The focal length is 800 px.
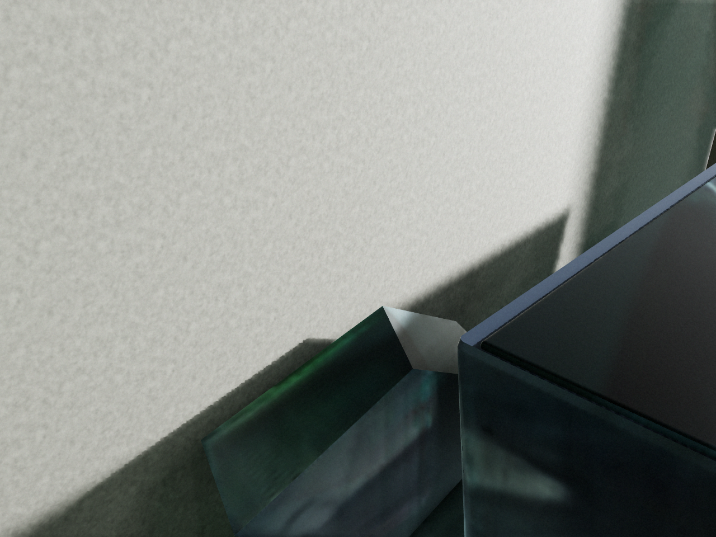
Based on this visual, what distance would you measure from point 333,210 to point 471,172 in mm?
131

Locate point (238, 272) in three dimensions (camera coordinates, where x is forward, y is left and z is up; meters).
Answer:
(0.379, 0.057, -0.002)

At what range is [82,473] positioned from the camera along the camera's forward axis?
0.347 m

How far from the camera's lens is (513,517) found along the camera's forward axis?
350 millimetres

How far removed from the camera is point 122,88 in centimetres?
29.7

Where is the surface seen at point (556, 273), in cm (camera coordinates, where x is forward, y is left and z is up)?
(38.2, -9.5, -0.2)

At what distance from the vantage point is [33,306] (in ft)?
0.985

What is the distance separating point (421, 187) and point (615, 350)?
185 millimetres

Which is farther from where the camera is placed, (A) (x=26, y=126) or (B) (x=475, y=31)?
(B) (x=475, y=31)

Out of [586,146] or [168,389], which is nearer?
[168,389]

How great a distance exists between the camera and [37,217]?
0.289 meters

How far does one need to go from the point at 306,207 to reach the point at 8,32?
17.3 centimetres

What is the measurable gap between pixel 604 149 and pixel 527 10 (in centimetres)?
20.4

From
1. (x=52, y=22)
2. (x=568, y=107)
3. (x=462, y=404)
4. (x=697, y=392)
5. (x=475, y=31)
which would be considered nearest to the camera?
(x=52, y=22)

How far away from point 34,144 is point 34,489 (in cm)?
14.6

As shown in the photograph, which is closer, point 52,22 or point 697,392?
point 52,22

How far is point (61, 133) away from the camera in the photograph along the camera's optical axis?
285mm

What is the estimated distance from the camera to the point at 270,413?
368mm

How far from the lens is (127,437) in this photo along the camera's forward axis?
0.361m

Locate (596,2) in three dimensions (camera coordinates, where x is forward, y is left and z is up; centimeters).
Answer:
(56.2, -16.8, 18.7)

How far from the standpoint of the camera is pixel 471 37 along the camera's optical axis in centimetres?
45.9

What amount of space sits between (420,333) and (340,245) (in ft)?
0.220

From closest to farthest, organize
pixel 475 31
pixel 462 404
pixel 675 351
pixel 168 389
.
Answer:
pixel 675 351, pixel 462 404, pixel 168 389, pixel 475 31
